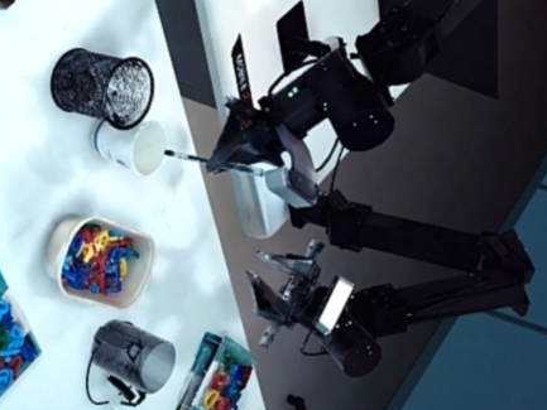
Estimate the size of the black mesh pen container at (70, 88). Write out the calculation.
True size: about 12.9 cm
Edge pixels: (53, 68), (152, 101)
Size in the image = sqrt((152 - 53)^2 + (101 - 68)^2) = 104 px
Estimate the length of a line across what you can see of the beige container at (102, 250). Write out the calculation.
True size: about 11.0 cm
Edge pixels: (83, 301), (114, 221)
Size in the image = sqrt((114 - 83)^2 + (301 - 221)^2) = 86 px
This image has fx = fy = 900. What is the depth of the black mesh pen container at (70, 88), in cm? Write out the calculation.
Distance = focal length * true size / size in the image = 900 * 12.9 / 104 = 111.6 cm
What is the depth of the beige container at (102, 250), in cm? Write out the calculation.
Distance = focal length * true size / size in the image = 900 * 11.0 / 86 = 115.1 cm
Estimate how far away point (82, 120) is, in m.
1.171
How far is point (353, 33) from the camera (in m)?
1.686
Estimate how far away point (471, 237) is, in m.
1.453
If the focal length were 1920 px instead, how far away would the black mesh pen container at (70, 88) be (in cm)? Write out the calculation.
Distance = focal length * true size / size in the image = 1920 * 12.9 / 104 = 238.2 cm
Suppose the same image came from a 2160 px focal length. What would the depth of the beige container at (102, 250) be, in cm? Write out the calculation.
Distance = focal length * true size / size in the image = 2160 * 11.0 / 86 = 276.3 cm
